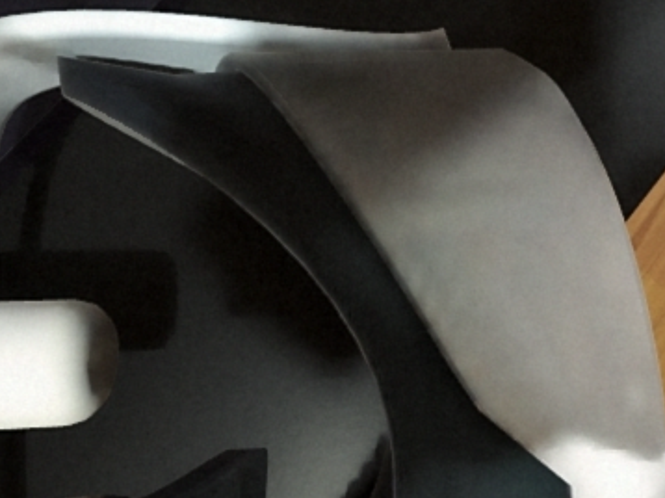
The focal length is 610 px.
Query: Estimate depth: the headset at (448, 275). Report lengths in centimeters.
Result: 11.5 centimeters
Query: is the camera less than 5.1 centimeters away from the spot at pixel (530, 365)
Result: no
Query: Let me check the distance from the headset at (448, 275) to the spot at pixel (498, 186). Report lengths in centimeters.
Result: 2.1 centimeters
